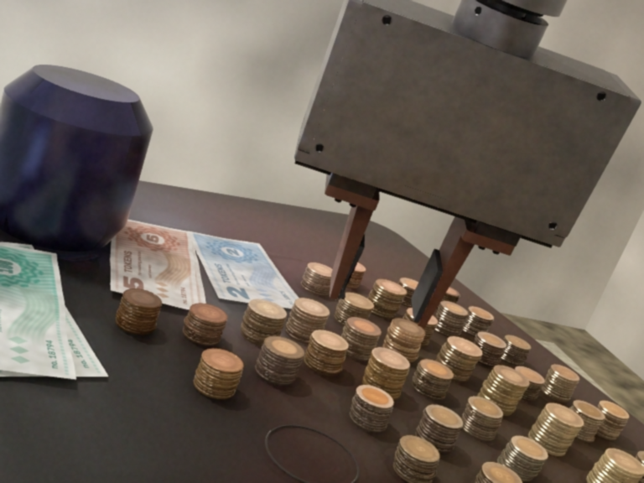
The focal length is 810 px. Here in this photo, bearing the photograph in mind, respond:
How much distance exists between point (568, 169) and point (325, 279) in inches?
13.19

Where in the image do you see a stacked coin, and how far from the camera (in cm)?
[216, 314], 55.5 cm

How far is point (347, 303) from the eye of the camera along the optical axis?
2.153 feet

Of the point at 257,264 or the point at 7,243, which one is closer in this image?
the point at 7,243

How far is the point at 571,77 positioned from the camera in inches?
14.54

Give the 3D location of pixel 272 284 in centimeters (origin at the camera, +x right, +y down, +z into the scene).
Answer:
(-4.2, 3.7, 68.5)

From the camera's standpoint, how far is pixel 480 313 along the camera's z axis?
74.3 centimetres

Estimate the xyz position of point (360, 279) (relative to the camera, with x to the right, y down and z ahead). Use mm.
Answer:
(36, 35, 748)

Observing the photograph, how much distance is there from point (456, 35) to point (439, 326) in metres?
0.39

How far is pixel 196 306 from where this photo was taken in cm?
55.6

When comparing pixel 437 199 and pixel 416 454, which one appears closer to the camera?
pixel 437 199

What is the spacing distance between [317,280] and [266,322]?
5.30 inches

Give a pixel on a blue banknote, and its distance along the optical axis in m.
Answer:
(260, 274), 0.697 m

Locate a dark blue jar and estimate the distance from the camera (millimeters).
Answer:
(68, 194), 583 millimeters

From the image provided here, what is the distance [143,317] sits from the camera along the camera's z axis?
20.68 inches

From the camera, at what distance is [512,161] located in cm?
39.0

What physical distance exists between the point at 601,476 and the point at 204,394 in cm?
27.2

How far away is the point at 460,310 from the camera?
0.72 m

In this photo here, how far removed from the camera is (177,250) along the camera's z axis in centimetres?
67.6

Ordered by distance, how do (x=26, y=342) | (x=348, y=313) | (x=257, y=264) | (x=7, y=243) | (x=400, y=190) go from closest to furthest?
(x=400, y=190)
(x=26, y=342)
(x=7, y=243)
(x=348, y=313)
(x=257, y=264)
